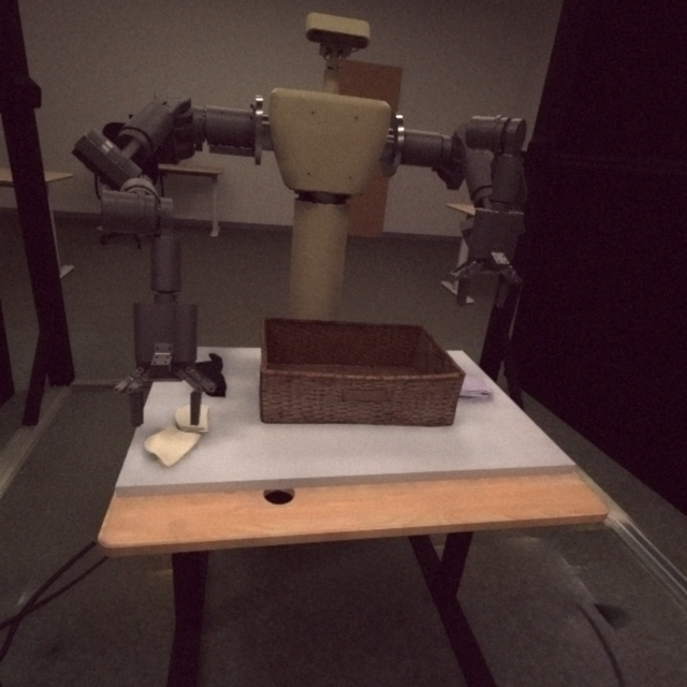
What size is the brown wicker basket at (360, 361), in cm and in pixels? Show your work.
Real size ≈ 38.3 cm
Opposite edges: (259, 370), (465, 374)
Apparent size = sqrt((465 - 259)^2 + (374 - 370)^2) = 206 px
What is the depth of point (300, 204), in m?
1.262
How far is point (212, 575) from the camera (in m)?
1.257
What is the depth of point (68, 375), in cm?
198.1
